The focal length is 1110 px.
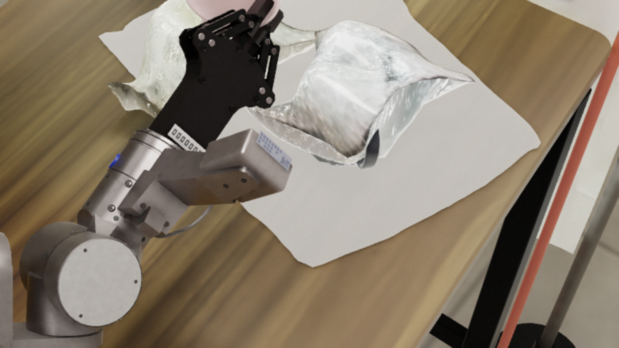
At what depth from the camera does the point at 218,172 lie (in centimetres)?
75.6

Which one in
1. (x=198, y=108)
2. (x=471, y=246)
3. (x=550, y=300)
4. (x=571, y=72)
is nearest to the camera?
(x=198, y=108)

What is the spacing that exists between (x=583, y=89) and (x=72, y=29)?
1.871ft

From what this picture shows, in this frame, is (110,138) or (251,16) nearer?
(251,16)

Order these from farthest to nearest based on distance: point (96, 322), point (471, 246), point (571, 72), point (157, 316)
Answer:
point (571, 72) → point (471, 246) → point (157, 316) → point (96, 322)

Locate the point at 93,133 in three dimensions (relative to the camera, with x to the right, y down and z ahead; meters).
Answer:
(-0.221, -0.042, 1.135)

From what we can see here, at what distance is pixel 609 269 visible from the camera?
78.91 inches

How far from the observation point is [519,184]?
3.713ft

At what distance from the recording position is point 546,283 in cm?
197.4

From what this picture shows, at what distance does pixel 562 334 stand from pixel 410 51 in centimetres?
95.4

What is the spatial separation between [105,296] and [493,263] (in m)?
0.801

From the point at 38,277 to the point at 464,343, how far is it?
96.9 cm

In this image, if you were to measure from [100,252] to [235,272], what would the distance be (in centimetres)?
25.6

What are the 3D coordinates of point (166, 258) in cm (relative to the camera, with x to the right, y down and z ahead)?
(-13.4, 8.0, 104.0)

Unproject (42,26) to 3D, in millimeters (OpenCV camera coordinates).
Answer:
(-297, -163, 1232)

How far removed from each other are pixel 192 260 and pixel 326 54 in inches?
9.37

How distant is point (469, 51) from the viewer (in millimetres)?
1255

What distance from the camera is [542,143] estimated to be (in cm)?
117.1

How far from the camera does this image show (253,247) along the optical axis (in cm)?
105.6

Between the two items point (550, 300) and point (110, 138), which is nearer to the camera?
point (110, 138)

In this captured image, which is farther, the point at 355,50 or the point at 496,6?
the point at 496,6

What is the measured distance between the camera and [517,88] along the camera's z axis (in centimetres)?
122.2

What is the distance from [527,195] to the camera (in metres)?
1.374
